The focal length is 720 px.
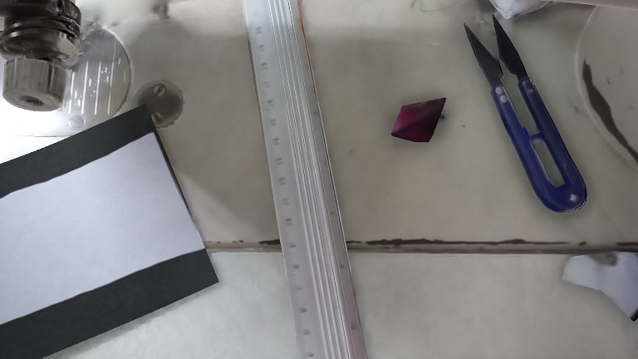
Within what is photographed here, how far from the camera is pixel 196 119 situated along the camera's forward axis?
1.148ft

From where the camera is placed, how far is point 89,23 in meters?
0.362

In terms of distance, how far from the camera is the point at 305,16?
0.369m

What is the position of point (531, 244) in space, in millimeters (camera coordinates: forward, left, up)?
(338, -100, -31)

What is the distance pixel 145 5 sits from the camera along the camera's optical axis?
1.204 feet

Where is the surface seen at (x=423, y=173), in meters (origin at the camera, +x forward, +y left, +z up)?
(0.346, -0.050, 0.003)

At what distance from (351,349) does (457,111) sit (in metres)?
0.128

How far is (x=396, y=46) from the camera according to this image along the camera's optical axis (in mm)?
365

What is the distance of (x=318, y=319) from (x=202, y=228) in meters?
0.069

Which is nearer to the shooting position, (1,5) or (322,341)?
(1,5)

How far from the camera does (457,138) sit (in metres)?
0.352

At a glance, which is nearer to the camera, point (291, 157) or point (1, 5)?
point (1, 5)

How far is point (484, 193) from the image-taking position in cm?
34.4

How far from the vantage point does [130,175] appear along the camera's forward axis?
0.338 meters

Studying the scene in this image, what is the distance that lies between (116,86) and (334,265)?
0.139 metres

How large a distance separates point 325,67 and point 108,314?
0.516ft

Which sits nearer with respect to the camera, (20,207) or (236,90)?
(20,207)

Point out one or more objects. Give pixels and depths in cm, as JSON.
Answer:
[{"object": "dark magenta scrap", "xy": [413, 117], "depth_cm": 34.4}, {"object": "ruler", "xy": [282, 129], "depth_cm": 34.7}, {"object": "blue thread snips", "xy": [567, 194], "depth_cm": 33.7}]
